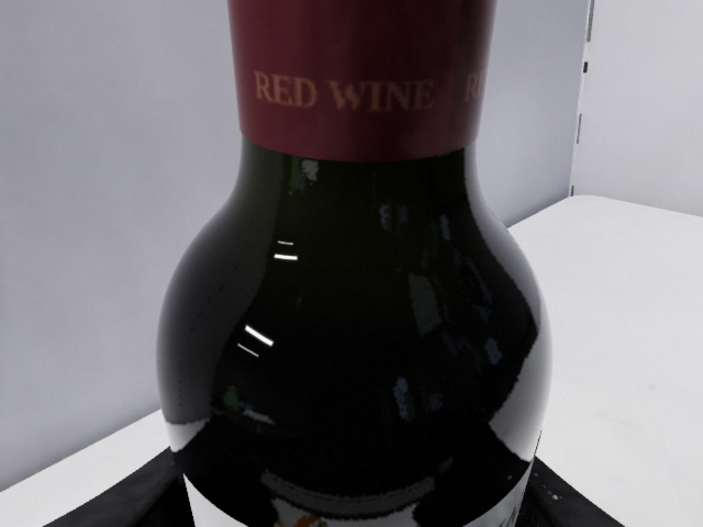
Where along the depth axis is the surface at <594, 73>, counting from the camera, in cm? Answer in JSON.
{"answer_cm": 56.8}
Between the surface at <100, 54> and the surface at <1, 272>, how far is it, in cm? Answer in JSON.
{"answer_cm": 13.1}
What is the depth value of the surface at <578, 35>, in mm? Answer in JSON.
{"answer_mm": 553}
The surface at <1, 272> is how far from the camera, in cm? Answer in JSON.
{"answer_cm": 27.4}
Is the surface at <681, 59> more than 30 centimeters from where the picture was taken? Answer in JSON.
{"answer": true}
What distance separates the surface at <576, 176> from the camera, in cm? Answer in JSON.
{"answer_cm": 62.7}
